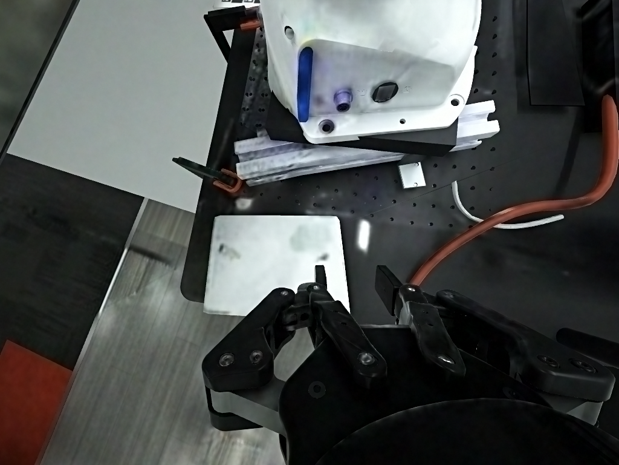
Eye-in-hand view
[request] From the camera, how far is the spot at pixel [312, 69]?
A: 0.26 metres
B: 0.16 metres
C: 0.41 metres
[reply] B
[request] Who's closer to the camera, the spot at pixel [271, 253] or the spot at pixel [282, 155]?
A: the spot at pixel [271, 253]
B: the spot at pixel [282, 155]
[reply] B
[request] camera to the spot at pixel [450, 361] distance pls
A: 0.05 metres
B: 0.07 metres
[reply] B
